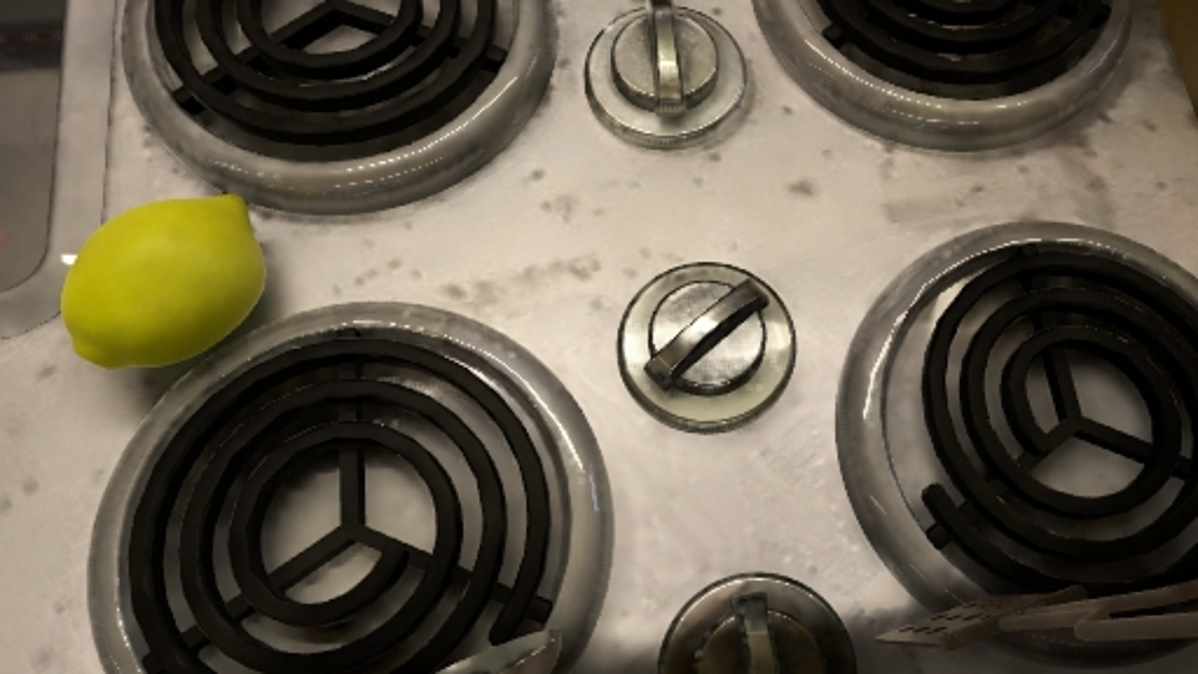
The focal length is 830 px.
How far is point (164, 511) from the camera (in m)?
0.211
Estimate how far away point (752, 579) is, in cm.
22.5
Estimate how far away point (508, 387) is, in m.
0.232
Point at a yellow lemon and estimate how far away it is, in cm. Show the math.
Location: (211, 282)
Opposite edges: (137, 206), (186, 360)
Apparent span = √((186 - 137)² + (360 - 206)²) = 162 px
True span ≈ 4.0 cm
Depth = focal length × true span / apparent span = 830 × 4.0 / 162 = 20.5 cm
